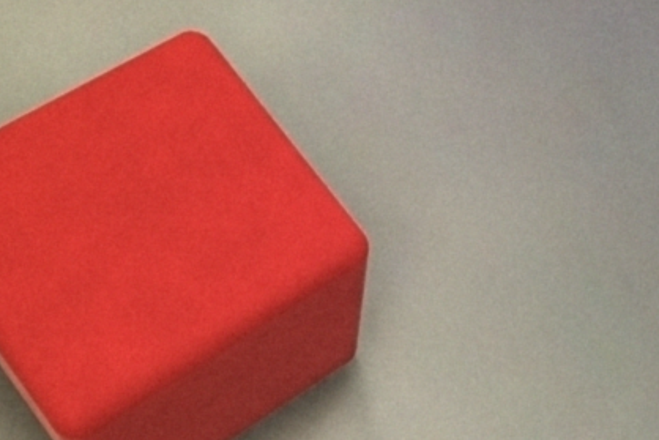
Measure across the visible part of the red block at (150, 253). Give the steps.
Actual span ≈ 4.7 cm
Edge pixels: (50, 101), (261, 420)
Span in the image = √((261 - 50)² + (420 - 101)²) = 382 px
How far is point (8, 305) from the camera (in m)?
0.130
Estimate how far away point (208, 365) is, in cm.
13.5
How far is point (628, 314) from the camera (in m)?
0.183
